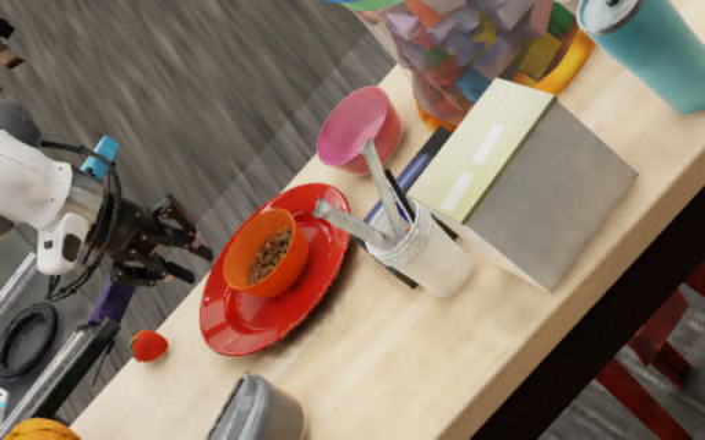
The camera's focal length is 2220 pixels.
how far is it the black pen seen at column 398, row 190 to the orange bowl seen at column 293, row 256
Answer in a sentence. Answer: The black pen seen at column 398, row 190 and the orange bowl seen at column 293, row 256 sit about 28 centimeters from each other.
how far away is the orange bowl seen at column 293, row 256 from the camera in this shot
Answer in a sentence. Answer: The z-distance from the camera to the orange bowl seen at column 293, row 256 is 276 centimeters.
Where along the depth axis is the spot at column 222, row 259, counting from the camera? Answer in a sentence. Answer: The camera's distance to the spot at column 222, row 259 comes out to 290 centimeters.
